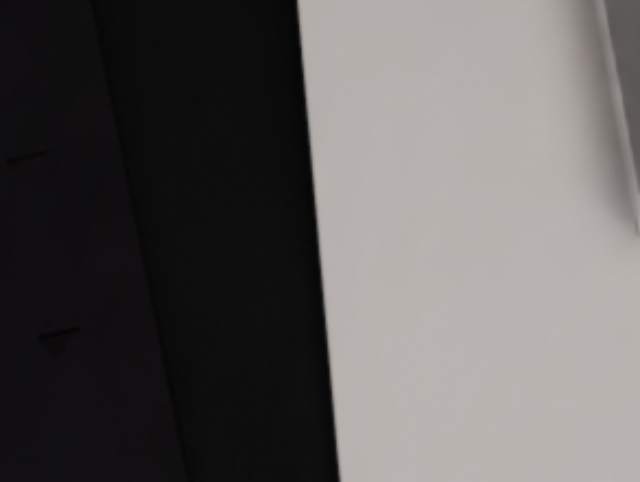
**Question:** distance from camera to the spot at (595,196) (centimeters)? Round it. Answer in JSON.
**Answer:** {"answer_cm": 44}

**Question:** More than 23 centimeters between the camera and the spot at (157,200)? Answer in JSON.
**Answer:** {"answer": true}

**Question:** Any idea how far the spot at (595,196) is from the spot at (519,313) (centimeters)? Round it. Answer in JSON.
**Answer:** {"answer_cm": 2}

